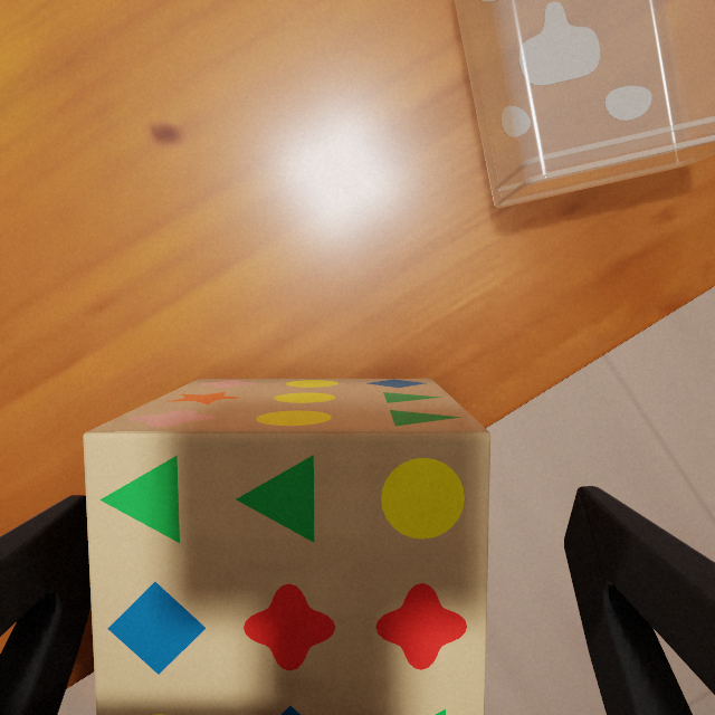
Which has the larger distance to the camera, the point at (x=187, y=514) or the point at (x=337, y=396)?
the point at (x=337, y=396)

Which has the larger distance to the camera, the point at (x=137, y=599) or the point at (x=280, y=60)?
the point at (x=280, y=60)

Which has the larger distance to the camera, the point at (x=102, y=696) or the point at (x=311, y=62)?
the point at (x=311, y=62)

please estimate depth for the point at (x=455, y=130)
~12.3 cm

